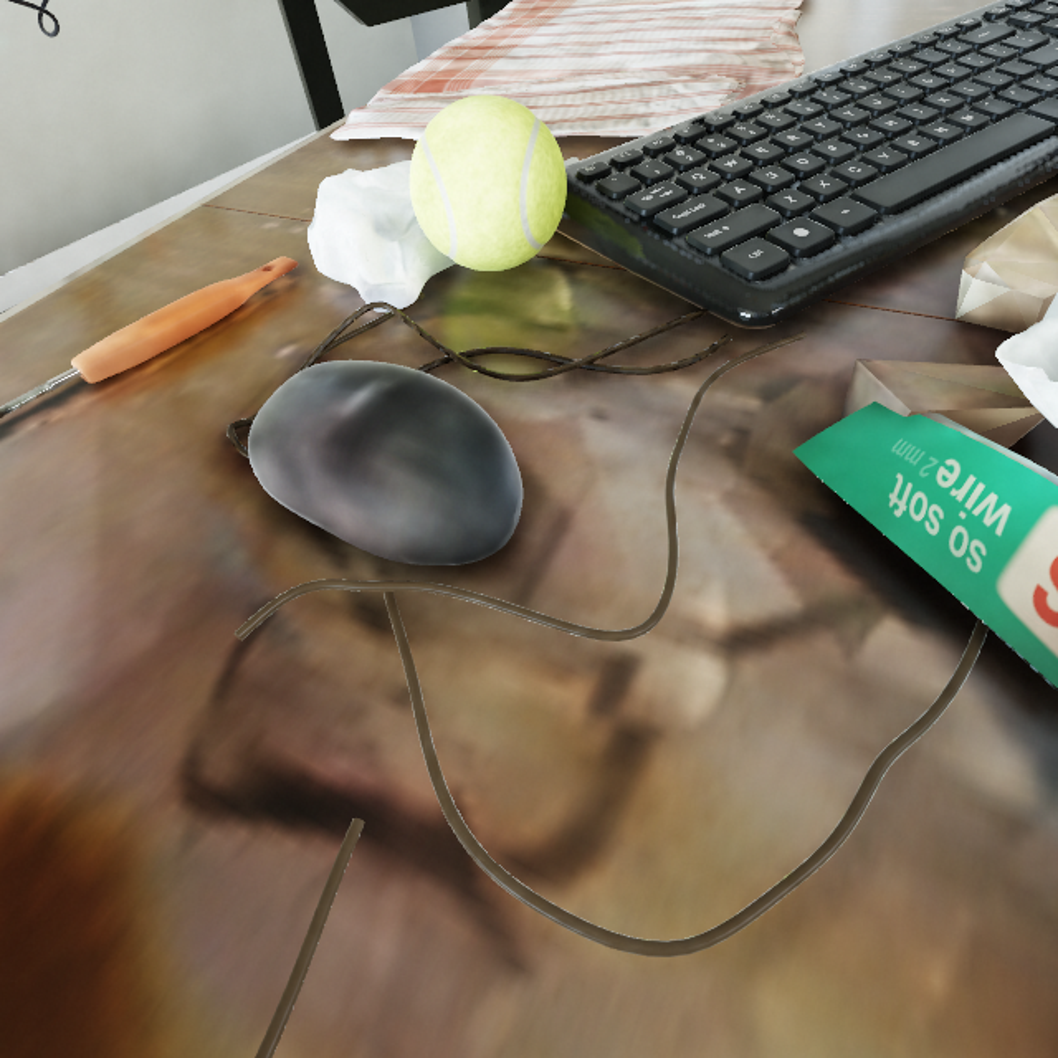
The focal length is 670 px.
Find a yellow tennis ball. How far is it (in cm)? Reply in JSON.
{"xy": [468, 181], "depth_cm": 25.1}
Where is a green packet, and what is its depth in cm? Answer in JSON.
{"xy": [971, 528], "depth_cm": 15.6}
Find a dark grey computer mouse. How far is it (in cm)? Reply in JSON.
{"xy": [399, 467], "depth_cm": 17.6}
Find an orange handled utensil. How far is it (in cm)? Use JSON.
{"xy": [220, 301], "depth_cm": 29.0}
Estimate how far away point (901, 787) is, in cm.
13.6
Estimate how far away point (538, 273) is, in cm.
29.4
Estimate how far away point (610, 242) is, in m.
0.279
